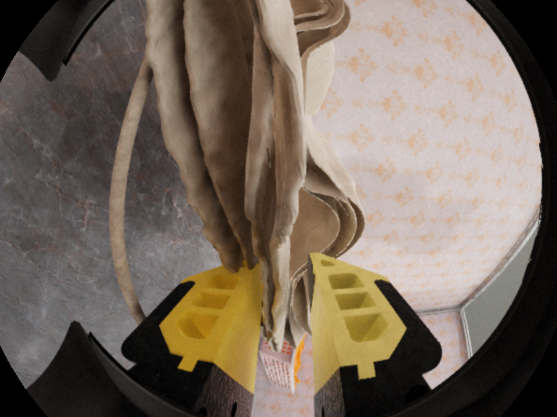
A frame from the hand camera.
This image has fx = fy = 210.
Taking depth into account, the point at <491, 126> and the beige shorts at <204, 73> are 55.8 cm apart.
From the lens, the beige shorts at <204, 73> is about 4.4 cm away.
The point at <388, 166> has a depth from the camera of 40.0 cm.
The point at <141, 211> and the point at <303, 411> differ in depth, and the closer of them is the point at <141, 211>.
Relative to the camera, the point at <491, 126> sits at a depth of 26.4 cm.
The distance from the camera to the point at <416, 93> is 28.7 cm.
